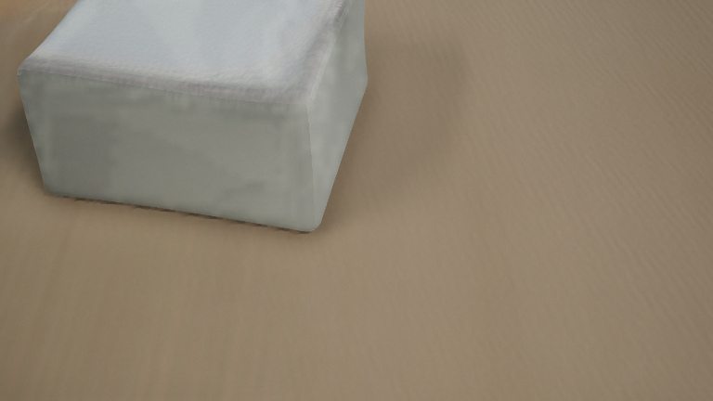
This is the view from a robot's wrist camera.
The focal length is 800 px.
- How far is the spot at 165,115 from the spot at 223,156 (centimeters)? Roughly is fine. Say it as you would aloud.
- Two centimetres.
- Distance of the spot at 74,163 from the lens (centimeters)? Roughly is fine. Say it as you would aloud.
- Twenty-eight centimetres.
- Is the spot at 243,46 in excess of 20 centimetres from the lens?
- Yes.
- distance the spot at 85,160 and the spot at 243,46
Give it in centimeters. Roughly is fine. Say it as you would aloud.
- Seven centimetres.
